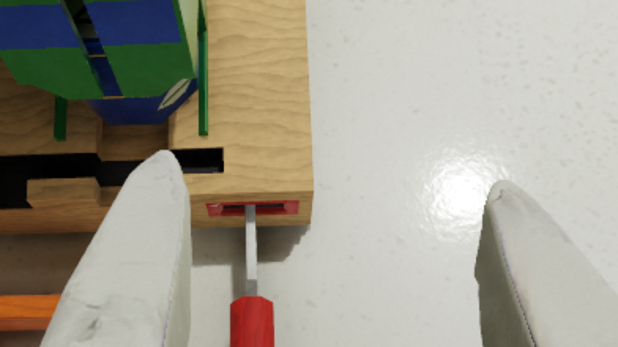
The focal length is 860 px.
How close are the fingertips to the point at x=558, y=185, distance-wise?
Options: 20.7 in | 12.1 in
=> 12.1 in
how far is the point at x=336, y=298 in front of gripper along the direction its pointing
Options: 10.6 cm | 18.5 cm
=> 18.5 cm
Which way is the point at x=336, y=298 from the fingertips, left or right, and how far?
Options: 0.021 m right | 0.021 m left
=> 0.021 m right
